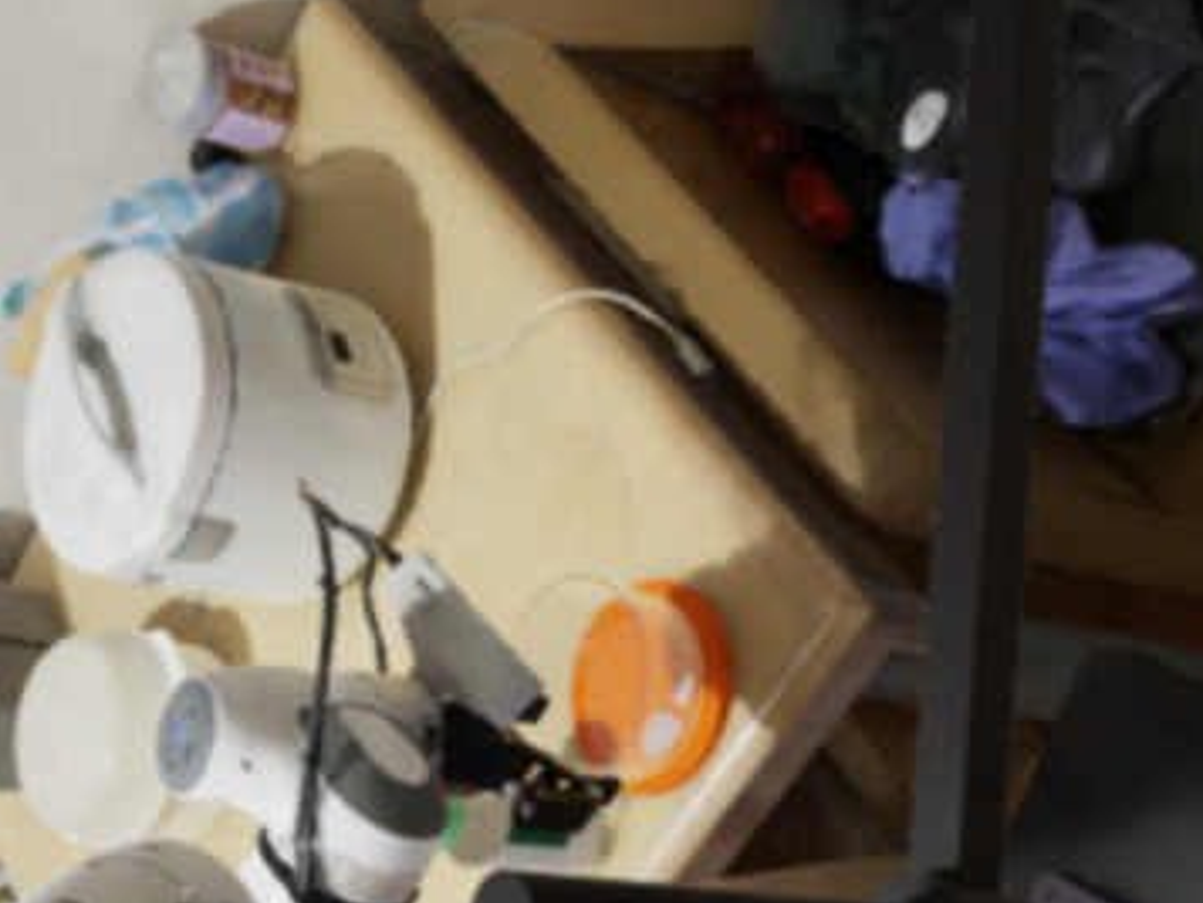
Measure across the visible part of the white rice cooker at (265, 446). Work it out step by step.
Physical size ≈ 32.9 cm
Edge pixels: (31, 391), (405, 479)
Apparent size = √((405 − 31)² + (479 − 391)²) = 384 px
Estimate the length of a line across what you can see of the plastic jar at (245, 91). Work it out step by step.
Physical size ≈ 8.0 cm
Edge pixels: (230, 145), (256, 56)
Apparent size = √((256 − 230)² + (145 − 56)²) = 93 px
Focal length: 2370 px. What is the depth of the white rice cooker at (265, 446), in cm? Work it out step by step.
Distance = focal length × physical size / apparent size = 2370 × 32.9 / 384 = 203.1 cm
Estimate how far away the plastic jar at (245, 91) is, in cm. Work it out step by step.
Distance = focal length × physical size / apparent size = 2370 × 8.0 / 93 = 203.9 cm
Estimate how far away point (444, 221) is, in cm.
196.9
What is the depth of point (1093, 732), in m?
1.49
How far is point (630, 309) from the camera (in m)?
1.92
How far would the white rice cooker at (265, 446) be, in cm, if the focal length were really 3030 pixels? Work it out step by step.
Distance = focal length × physical size / apparent size = 3030 × 32.9 / 384 = 259.6 cm
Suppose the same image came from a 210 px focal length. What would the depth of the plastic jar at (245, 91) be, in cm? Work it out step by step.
Distance = focal length × physical size / apparent size = 210 × 8.0 / 93 = 18.1 cm
